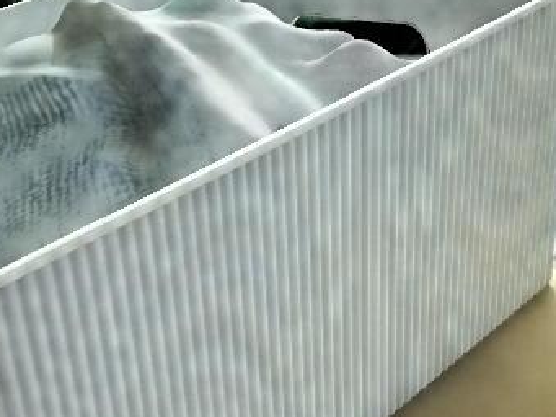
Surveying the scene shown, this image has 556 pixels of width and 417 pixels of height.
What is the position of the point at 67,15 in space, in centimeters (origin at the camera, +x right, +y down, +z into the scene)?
(-10.8, -9.9, 52.2)

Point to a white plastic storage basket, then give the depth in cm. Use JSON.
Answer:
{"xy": [361, 220], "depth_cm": 40.7}

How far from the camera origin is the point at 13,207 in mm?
422

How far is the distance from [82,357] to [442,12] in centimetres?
33.3

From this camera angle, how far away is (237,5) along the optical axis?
52.9cm

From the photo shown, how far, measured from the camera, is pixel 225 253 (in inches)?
13.72

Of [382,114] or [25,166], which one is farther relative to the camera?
[25,166]

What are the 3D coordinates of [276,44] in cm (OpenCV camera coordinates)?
(-0.1, -8.0, 50.9)

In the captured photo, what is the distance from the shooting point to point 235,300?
358 millimetres

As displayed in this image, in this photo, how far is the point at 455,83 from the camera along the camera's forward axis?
434 millimetres

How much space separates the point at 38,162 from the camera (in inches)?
17.11

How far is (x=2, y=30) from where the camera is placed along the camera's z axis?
58.8 centimetres

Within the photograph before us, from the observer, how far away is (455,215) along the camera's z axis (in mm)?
465

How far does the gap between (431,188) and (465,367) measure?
0.350 ft

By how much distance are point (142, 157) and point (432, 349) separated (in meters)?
0.163

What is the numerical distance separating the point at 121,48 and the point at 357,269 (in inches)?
6.22

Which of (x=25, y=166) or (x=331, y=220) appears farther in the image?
(x=25, y=166)
